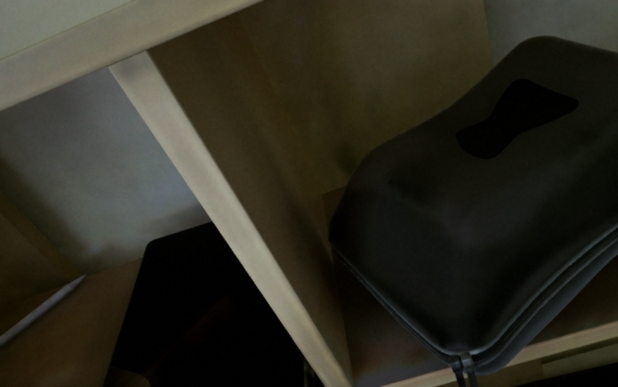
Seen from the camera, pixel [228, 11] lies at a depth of 18 cm.
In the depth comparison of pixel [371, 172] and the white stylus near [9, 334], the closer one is pixel [371, 172].
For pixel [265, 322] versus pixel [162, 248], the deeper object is pixel [162, 248].
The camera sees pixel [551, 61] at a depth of 33 cm.
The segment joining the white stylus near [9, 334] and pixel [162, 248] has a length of 18 cm.
